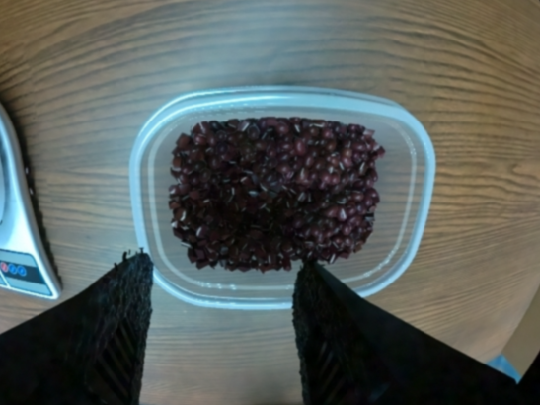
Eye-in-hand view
### is the spot at [374, 189] more distant from the lens than the clear plastic container at [151, 150]
Yes or no?
yes

### Quick one: depth of the spot at [295, 260]? Measure in centimetres.
18.2 cm

### What is the distance between the camera and the spot at [144, 283]? Measure in centimetres.
8.4 cm

